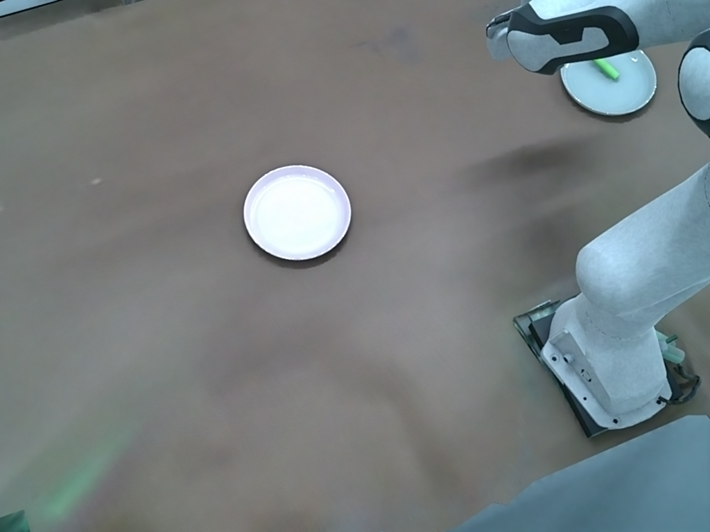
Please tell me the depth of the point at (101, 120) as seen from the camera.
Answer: about 1.54 m
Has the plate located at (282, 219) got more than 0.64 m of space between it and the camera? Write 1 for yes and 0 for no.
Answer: 1
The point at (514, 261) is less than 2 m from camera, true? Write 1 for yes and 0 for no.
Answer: 1
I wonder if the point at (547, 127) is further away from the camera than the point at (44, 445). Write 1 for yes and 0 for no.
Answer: 1
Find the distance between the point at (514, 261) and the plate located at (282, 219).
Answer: about 0.41 m
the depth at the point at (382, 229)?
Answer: about 1.48 m
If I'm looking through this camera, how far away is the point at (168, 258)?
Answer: about 1.44 m
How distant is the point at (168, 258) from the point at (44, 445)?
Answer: about 0.36 m
